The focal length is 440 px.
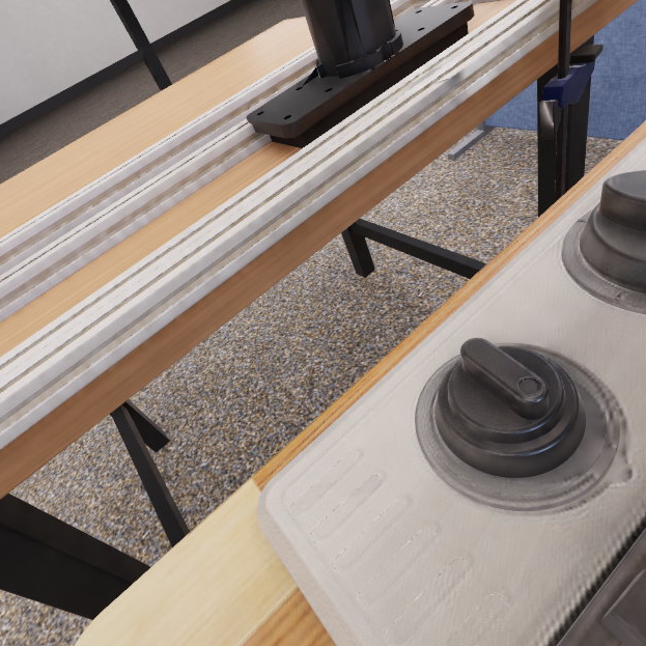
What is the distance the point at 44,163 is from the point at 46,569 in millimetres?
536

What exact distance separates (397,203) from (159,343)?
1.086 m

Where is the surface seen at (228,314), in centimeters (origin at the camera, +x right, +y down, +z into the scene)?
(-5.4, -0.5, 25.1)

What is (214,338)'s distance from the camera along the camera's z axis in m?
1.081

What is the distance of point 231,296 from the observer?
247mm

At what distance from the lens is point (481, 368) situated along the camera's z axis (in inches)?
4.12

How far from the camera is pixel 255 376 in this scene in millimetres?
941

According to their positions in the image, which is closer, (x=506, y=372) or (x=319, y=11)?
(x=506, y=372)

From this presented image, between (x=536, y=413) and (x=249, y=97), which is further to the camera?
(x=249, y=97)

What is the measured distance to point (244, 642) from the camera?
11.2 cm

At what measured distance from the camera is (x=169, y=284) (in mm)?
217

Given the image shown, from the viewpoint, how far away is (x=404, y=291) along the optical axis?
3.170ft

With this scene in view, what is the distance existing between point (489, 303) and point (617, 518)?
0.072m

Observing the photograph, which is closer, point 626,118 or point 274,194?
point 274,194

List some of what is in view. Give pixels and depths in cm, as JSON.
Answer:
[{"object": "stove knob", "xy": [527, 434], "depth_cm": 9.9}]

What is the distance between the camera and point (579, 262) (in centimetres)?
14.3

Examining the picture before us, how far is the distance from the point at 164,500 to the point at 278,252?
0.493 metres

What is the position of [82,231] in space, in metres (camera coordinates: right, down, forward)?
(-0.168, -0.064, 0.305)
